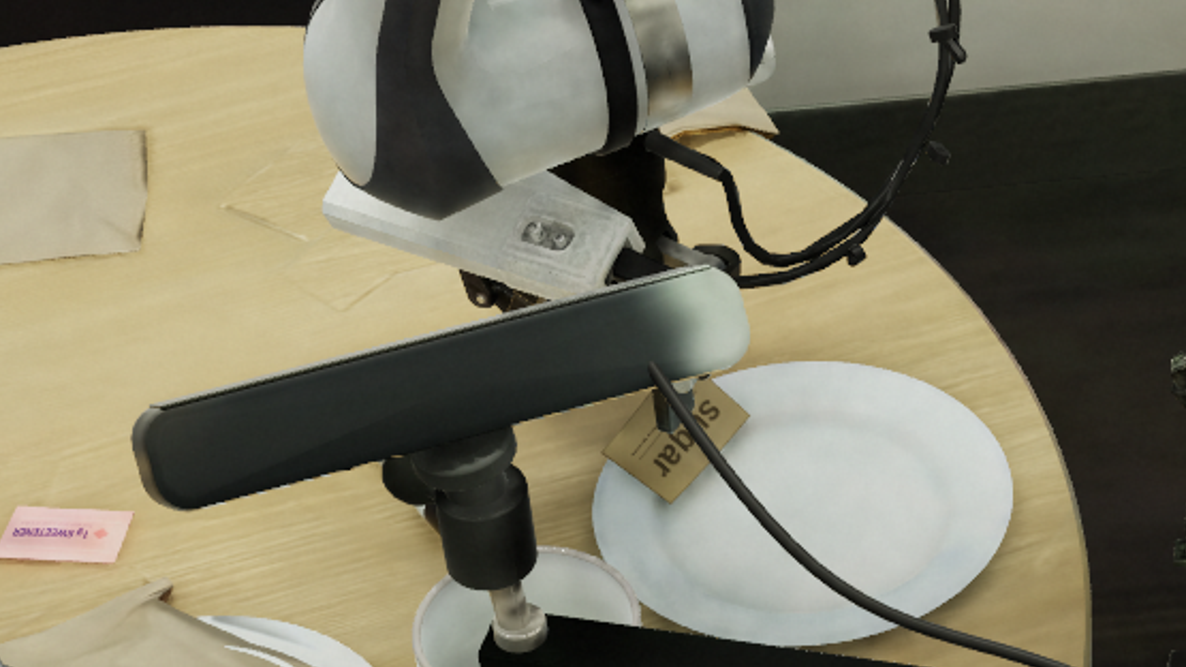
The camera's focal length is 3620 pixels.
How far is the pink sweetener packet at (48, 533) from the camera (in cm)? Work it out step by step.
Actual size: about 5.5 cm
Endpoints: (4, 532), (123, 537)
Size in pixels = sqrt((123 - 4)^2 + (537 - 532)^2) = 119 px
Depth = focal length * actual size / size in pixels = 3620 * 5.5 / 119 = 167.3 cm
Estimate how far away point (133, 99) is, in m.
1.894
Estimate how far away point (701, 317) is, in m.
1.032
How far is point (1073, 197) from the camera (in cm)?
297.1
